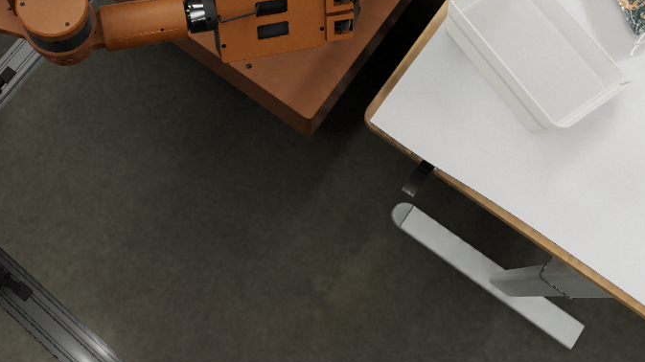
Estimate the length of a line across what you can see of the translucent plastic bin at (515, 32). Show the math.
Physical size ≈ 14.7 cm
Opposite edges: (487, 80), (570, 12)
Apparent size = √((570 − 487)² + (80 − 12)²) = 107 px
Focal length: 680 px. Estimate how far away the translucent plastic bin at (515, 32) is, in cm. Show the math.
Depth = focal length × physical size ÷ apparent size = 680 × 14.7 ÷ 107 = 93.4 cm
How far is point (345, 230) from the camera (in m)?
1.550
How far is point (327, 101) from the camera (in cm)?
136.4
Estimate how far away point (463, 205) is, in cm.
155.1
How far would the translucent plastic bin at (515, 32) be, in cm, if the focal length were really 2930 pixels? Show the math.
Depth = focal length × physical size ÷ apparent size = 2930 × 14.7 ÷ 107 = 402.5 cm
